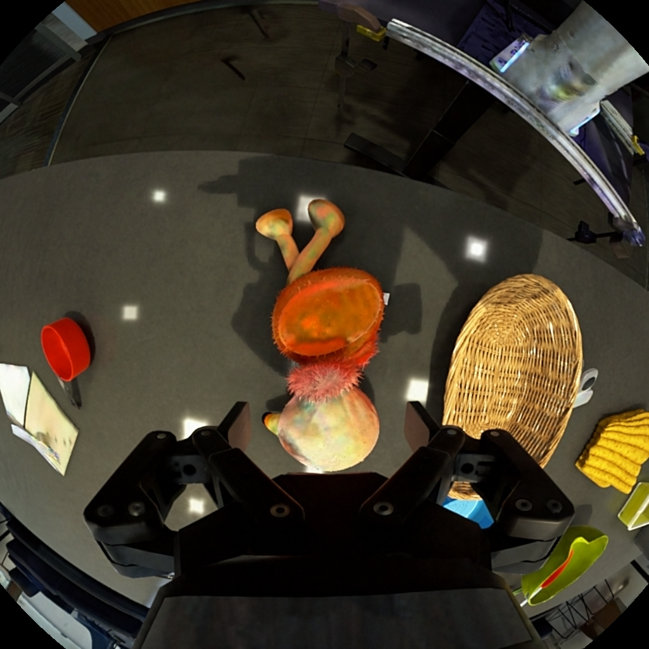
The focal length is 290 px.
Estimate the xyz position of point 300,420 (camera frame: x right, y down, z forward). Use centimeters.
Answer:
(-1.8, 7.2, 20.6)

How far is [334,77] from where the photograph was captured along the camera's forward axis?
102.5cm

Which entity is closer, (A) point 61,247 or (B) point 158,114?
(A) point 61,247

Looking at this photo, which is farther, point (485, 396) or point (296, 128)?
point (296, 128)

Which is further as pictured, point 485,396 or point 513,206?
point 513,206

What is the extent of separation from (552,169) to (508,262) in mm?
1548

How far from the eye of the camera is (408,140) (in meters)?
1.07

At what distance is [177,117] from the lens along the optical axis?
105.4cm

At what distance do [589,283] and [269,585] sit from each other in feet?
1.39

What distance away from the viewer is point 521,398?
26.5 cm

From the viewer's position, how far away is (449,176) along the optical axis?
3.571ft

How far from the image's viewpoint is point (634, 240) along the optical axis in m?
0.27

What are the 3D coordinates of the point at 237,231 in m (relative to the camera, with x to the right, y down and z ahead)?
(-0.082, -0.088, 0.252)

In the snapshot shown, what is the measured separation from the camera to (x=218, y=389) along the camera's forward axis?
273mm

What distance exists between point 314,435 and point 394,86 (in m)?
1.53

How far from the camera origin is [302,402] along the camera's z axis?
215 millimetres

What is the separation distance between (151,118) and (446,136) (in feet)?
4.75
